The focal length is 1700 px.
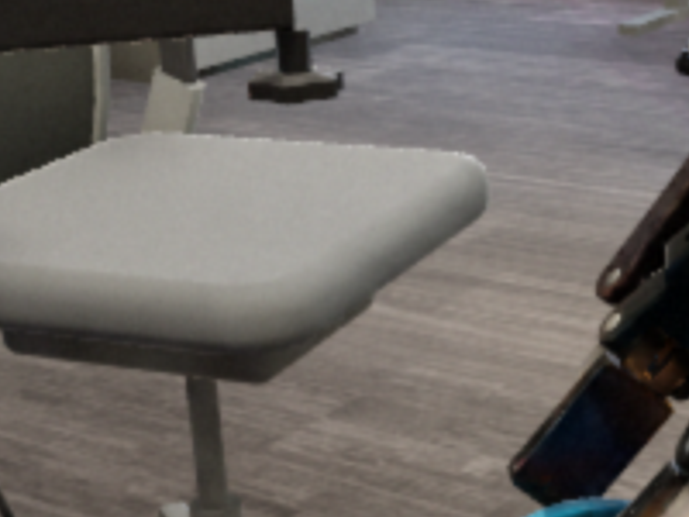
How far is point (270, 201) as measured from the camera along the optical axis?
5.361 feet

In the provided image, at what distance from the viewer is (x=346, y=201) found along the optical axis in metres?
1.62

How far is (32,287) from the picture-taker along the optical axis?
4.816 ft

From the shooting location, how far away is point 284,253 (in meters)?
1.48

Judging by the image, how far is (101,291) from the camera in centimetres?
143.8

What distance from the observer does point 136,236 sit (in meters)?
1.55
